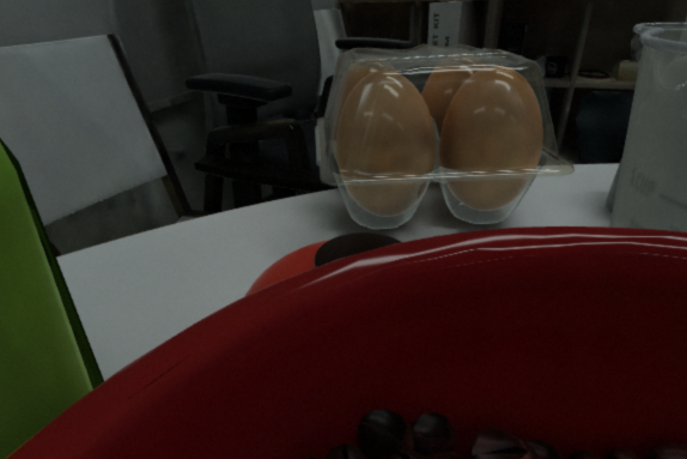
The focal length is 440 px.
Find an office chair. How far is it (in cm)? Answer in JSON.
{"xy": [271, 49], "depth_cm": 119.5}
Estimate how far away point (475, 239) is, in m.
0.082
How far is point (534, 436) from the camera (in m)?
0.084
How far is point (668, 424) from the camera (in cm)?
8.0
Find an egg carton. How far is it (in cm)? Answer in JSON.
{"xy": [487, 142], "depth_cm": 17.4}
